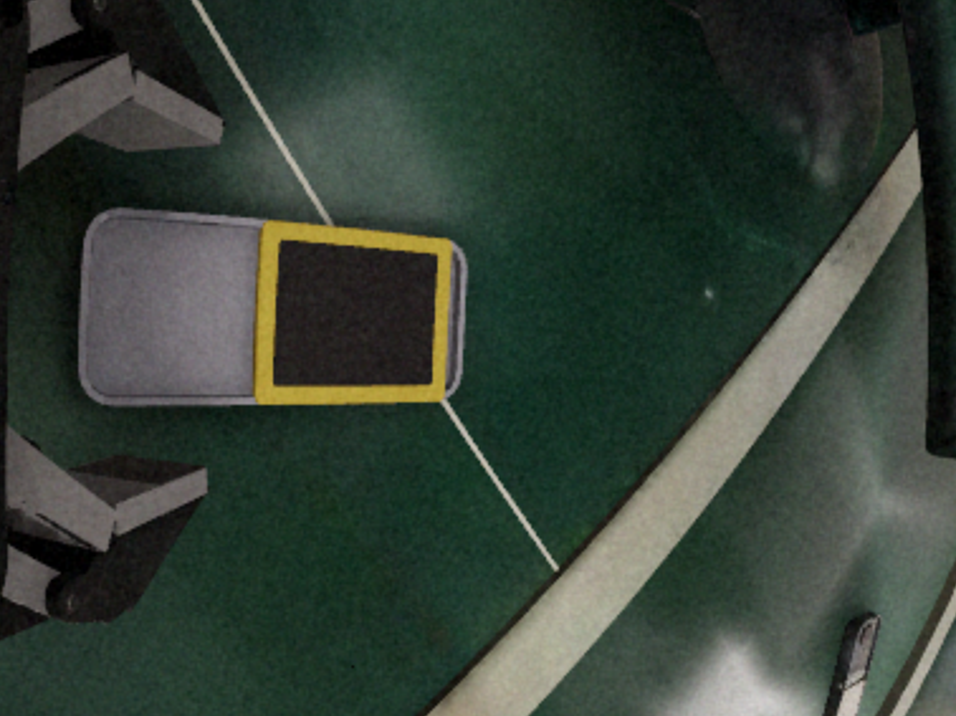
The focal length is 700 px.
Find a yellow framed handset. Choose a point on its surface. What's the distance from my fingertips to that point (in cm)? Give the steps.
Where the fingertips would meet: pixel (178, 305), depth ≈ 15.6 cm
Yellow framed handset: pixel (160, 325), depth ≈ 16.6 cm
Ahead = object depth - fingertip depth = 16.6 - 15.6 = 1.0 cm
Right of the fingertips ≈ -1.1 cm
Down from the fingertips ≈ 0.4 cm
Total distance = √(ahead² + right² + down²) = √(1.0² + (-1.1)² + 0.4²) = 1.5 cm
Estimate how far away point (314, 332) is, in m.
0.188
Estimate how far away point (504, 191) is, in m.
0.238
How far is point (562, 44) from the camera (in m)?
0.249
